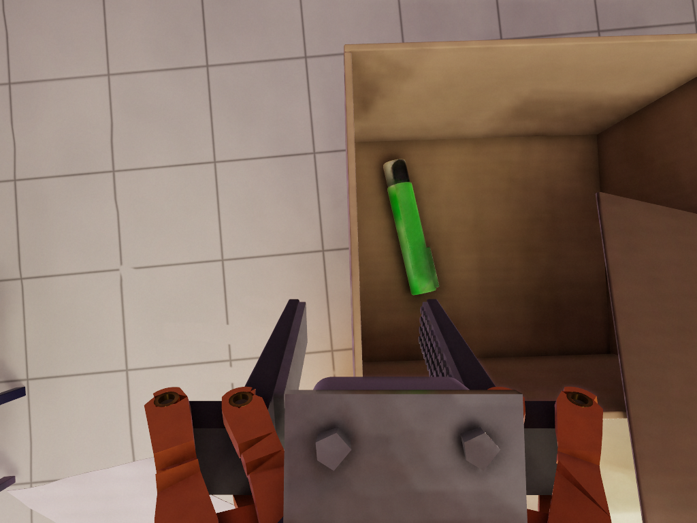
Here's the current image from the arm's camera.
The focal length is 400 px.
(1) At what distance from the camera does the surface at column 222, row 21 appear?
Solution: 1.38 m.
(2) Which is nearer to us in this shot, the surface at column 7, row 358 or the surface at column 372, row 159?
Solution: The surface at column 372, row 159.
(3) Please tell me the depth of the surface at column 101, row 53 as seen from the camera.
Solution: 1.38 m.
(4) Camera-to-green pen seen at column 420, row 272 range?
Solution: 0.32 m.
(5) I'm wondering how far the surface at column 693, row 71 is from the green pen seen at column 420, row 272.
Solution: 0.21 m.
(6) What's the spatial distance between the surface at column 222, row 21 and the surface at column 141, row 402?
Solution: 1.33 m.
